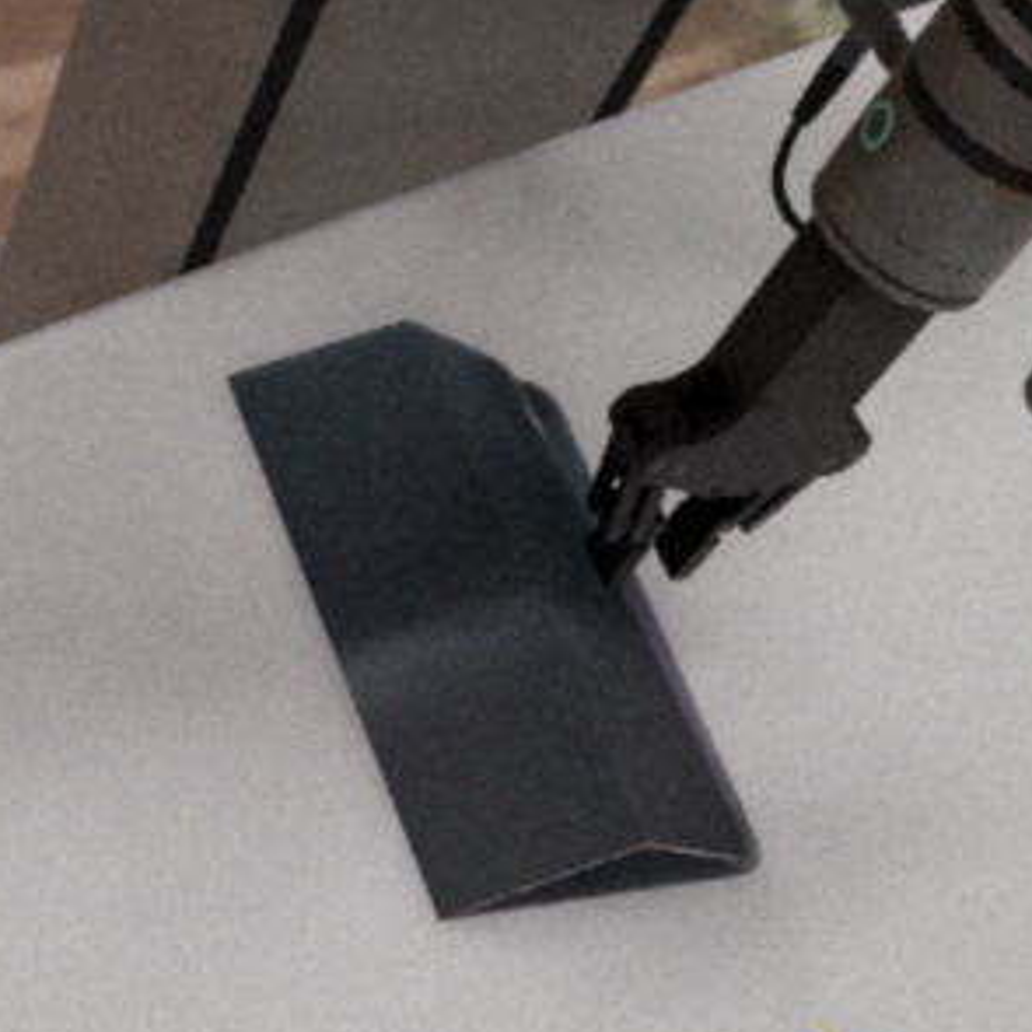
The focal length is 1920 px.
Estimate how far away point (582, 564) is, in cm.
65.7
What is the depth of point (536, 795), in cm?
58.5
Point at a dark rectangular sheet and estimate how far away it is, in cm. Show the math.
Pixel: (425, 547)
Edges: (381, 326), (604, 895)
Apparent span = √((604 − 381)² + (895 − 326)²) = 611 px
True span ≈ 21.2 cm
Distance from the camera = focal length × true span / apparent span = 1920 × 21.2 / 611 = 66.6 cm
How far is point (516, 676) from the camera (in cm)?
60.3
